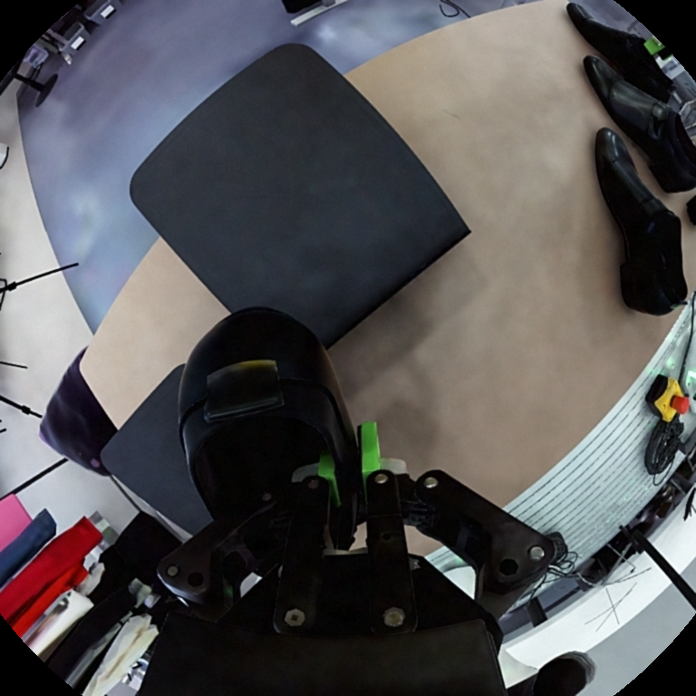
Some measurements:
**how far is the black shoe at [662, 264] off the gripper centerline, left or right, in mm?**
right 361 mm

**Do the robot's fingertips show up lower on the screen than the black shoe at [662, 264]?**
yes

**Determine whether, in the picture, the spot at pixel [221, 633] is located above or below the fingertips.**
below

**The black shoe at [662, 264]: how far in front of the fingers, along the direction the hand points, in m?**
about 0.100 m

